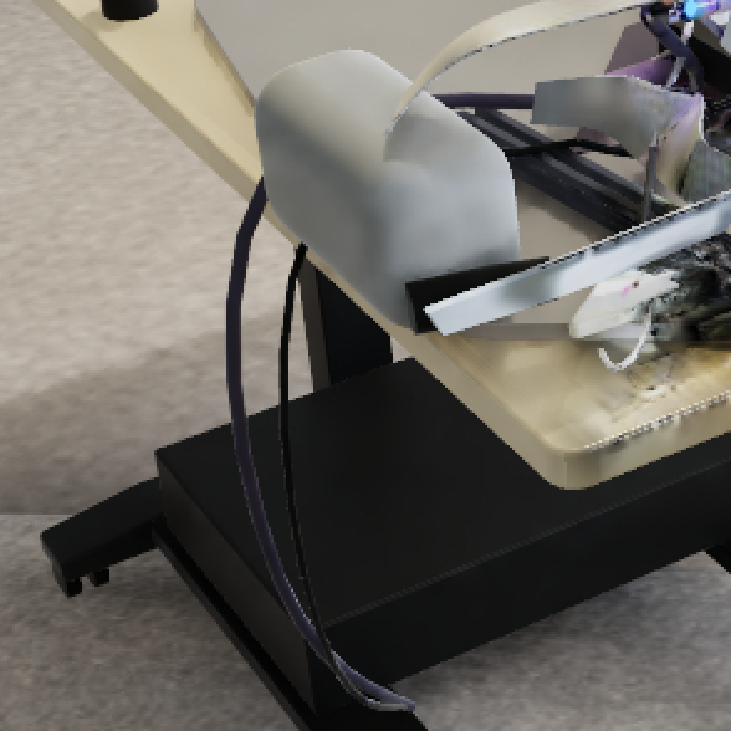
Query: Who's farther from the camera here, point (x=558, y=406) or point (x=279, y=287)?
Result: point (x=279, y=287)
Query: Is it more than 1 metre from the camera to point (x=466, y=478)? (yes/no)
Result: yes
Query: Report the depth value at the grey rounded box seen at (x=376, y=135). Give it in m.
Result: 1.05 metres
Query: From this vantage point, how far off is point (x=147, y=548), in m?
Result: 2.10 metres
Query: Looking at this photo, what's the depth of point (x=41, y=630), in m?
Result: 2.09 metres
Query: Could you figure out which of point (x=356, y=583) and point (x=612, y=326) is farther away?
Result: point (x=356, y=583)
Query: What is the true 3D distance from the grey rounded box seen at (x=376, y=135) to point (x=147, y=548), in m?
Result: 1.11 metres
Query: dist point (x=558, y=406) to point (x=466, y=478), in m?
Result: 0.91 metres
